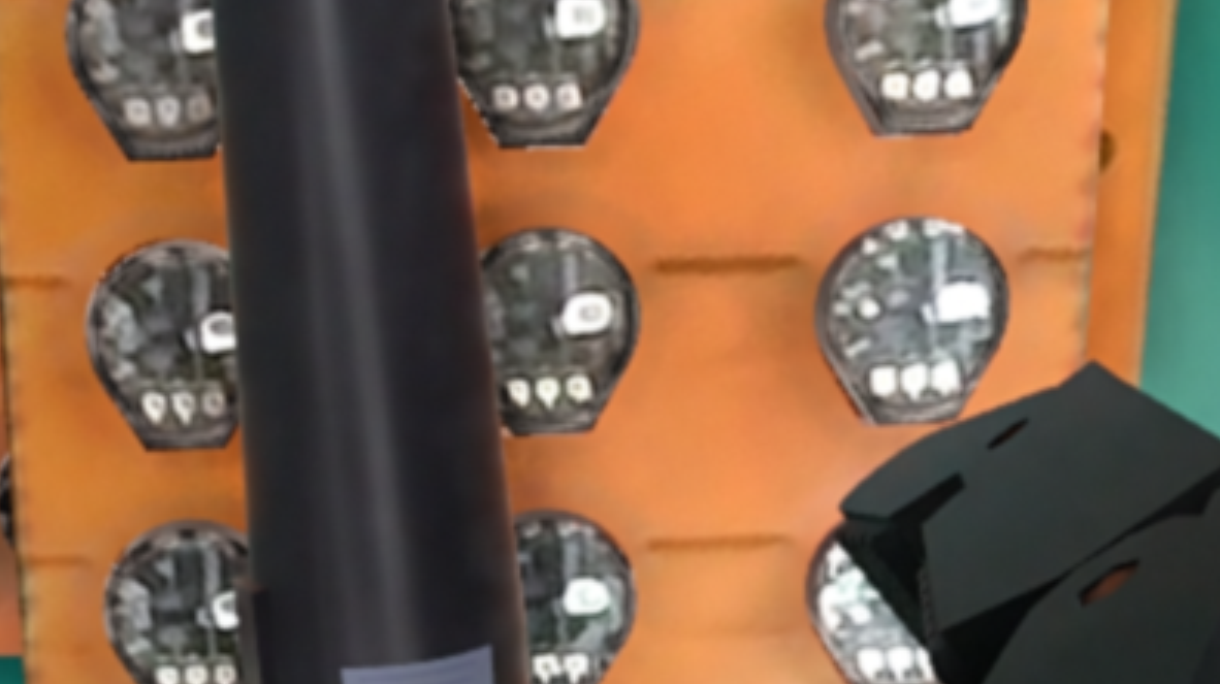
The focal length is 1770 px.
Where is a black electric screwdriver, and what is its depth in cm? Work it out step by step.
Position in the image: (320, 286)
Edges: (226, 237), (473, 210)
Size in the image = √((473 - 226)² + (237 - 210)²) = 248 px
Real size ≈ 3.1 cm
Distance = focal length × real size / size in the image = 1770 × 3.1 / 248 = 22.1 cm
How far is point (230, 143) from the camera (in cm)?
21.8
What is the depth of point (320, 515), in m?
0.218
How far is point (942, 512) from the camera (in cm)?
13.3
